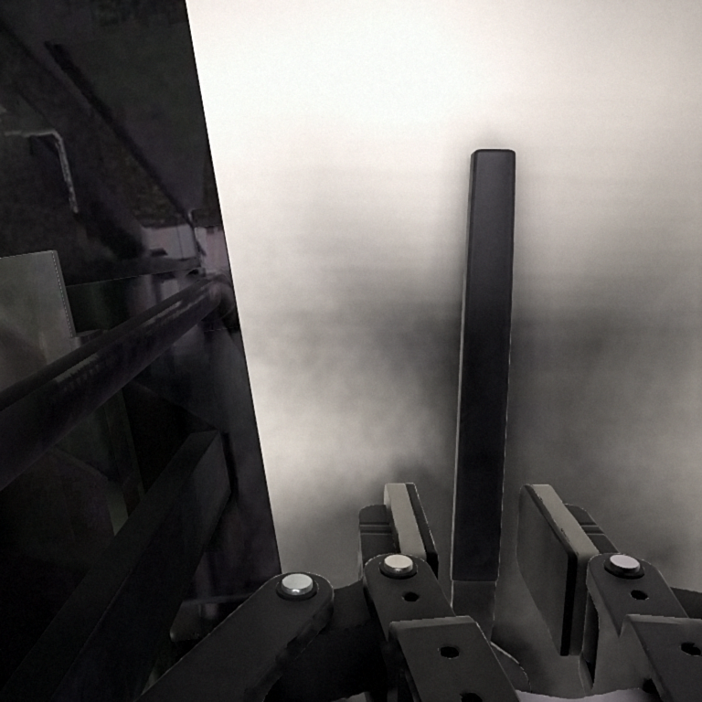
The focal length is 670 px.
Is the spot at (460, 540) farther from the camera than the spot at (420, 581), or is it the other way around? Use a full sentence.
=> Given the spot at (460, 540) and the spot at (420, 581), the farther one from the lens is the spot at (460, 540).
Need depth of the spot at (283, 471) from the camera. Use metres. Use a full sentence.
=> Looking through the camera, the spot at (283, 471) is about 0.185 meters away.
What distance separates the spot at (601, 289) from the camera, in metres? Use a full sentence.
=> The spot at (601, 289) has a depth from the camera of 0.175 meters.
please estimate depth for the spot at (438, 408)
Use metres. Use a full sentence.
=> The distance from the camera to the spot at (438, 408) is 0.181 meters.
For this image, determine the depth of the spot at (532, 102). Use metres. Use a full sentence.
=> The scene depth at the spot at (532, 102) is 0.165 meters.
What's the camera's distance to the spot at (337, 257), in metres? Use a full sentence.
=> The camera sees the spot at (337, 257) at a depth of 0.173 meters.
